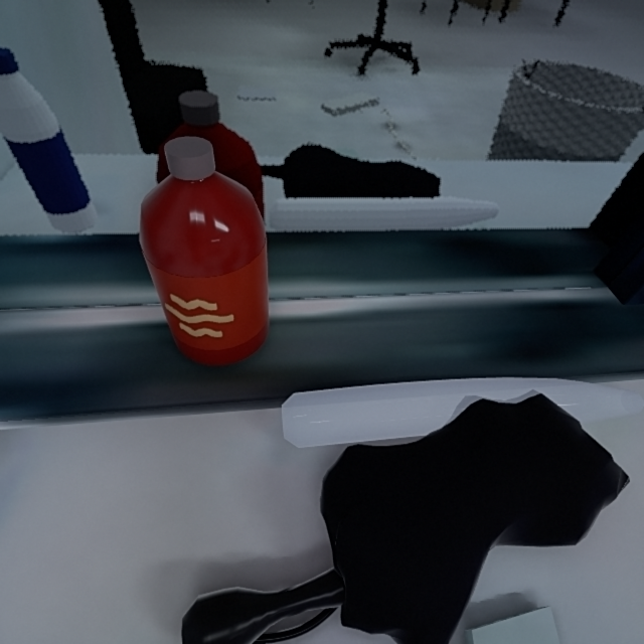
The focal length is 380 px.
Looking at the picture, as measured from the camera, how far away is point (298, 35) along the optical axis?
25.8cm

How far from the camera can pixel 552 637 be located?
26.3cm

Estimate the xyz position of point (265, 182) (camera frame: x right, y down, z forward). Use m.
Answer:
(-0.050, -0.123, 0.335)

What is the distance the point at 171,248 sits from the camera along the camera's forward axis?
0.27m

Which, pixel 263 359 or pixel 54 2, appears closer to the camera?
pixel 54 2

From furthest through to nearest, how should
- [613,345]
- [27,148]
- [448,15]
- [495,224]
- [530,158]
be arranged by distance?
[613,345], [495,224], [530,158], [27,148], [448,15]

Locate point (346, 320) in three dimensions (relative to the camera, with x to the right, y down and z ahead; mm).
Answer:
(28, -2, 436)

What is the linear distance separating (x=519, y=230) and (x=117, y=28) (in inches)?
15.70

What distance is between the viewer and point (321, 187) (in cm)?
34.6

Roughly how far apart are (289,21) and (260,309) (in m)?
0.22

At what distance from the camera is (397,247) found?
0.41 metres

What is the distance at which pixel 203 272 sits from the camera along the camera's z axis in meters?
0.28

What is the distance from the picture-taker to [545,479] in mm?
286

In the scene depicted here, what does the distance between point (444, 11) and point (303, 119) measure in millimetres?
118

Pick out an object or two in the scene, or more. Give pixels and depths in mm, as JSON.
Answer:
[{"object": "red bottle", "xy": [207, 235], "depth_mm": 269}, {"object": "long translucent container", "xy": [329, 426], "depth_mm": 324}, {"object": "black cloth", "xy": [455, 477], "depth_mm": 287}]

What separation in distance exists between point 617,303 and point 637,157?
201 mm

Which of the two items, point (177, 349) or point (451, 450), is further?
point (177, 349)

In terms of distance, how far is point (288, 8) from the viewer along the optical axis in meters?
0.25
